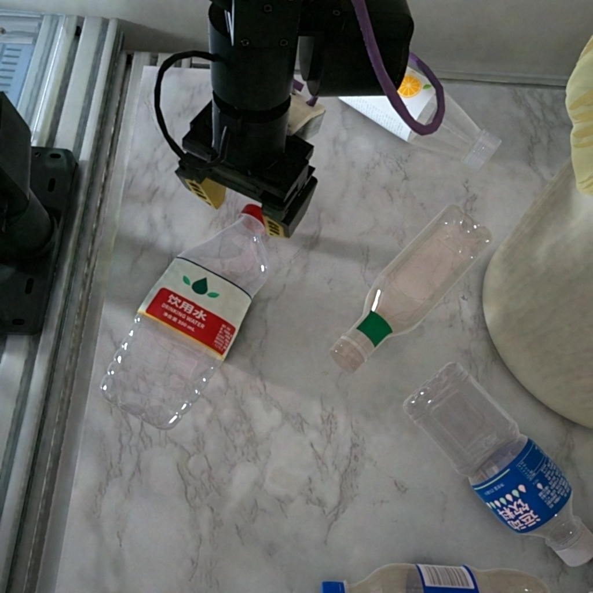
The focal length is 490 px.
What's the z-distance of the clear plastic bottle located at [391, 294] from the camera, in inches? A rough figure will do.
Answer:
17 inches
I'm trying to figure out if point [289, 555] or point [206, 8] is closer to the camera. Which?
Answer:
point [289, 555]
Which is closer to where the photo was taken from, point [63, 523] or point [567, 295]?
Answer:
point [567, 295]
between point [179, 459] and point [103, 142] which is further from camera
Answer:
point [103, 142]
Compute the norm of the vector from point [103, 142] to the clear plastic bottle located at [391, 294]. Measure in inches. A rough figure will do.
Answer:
15 inches
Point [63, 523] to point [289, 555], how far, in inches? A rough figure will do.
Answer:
7 inches
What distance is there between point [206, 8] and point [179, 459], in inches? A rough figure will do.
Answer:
20 inches
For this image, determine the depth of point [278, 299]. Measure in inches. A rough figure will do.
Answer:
19 inches
